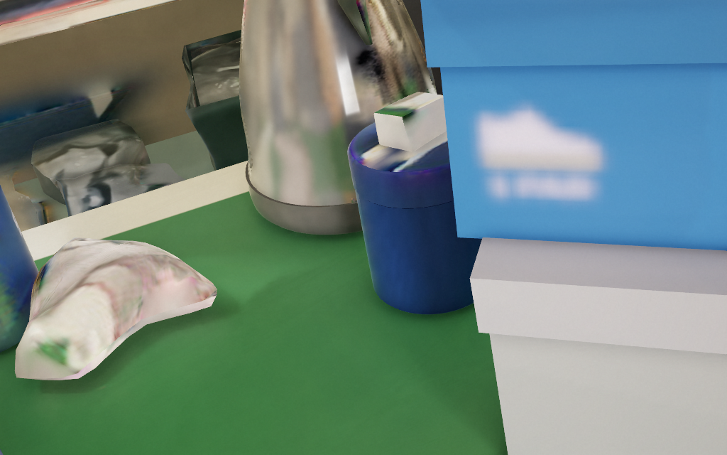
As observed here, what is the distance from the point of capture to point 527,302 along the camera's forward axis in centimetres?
32.7

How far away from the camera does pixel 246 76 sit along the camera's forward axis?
0.57m

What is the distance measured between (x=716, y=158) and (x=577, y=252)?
0.06 metres

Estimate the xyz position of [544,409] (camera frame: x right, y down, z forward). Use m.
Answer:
(0.080, 0.080, 0.364)

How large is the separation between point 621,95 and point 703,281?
7.5 cm

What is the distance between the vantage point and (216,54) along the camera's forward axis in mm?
1552

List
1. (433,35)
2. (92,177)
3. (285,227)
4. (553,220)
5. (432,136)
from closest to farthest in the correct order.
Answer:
(433,35) → (553,220) → (432,136) → (285,227) → (92,177)

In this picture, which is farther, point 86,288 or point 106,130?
point 106,130

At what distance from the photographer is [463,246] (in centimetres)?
47.4

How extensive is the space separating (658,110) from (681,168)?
25 mm

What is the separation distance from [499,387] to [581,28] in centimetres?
16.0

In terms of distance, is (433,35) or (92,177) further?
(92,177)

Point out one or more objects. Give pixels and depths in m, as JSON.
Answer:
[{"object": "crumpled white material", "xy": [87, 324], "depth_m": 0.488}]

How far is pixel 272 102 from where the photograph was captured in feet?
1.81

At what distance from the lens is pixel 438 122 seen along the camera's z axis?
46.7 centimetres

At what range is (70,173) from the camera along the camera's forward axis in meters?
1.69

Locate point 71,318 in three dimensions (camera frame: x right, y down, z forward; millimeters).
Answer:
(-171, 54, 485)

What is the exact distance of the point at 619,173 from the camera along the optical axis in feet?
1.03
